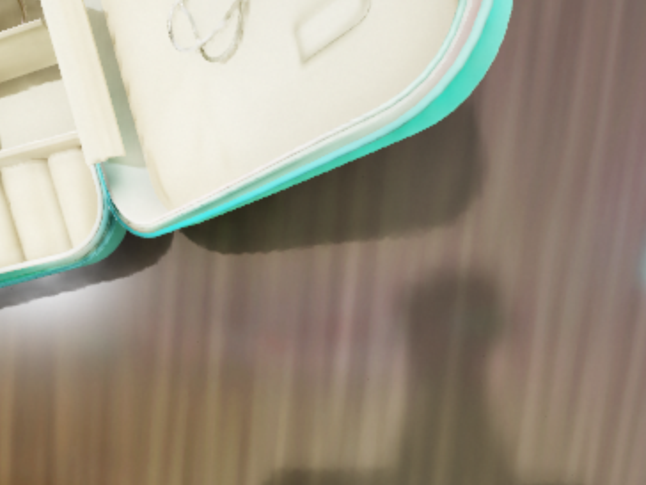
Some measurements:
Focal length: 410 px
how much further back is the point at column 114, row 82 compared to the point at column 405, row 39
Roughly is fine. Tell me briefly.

0.04 m.

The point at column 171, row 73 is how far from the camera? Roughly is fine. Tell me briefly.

0.11 m, roughly.

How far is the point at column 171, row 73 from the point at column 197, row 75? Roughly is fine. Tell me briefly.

Just about 0.01 m.

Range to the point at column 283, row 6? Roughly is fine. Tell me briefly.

I'd estimate 0.09 m.

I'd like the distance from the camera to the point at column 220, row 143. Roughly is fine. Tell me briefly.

That's 0.10 m.

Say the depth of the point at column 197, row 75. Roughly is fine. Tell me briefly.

About 0.10 m.

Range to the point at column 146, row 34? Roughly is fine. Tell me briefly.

The camera is 0.11 m from the point at column 146, row 34.

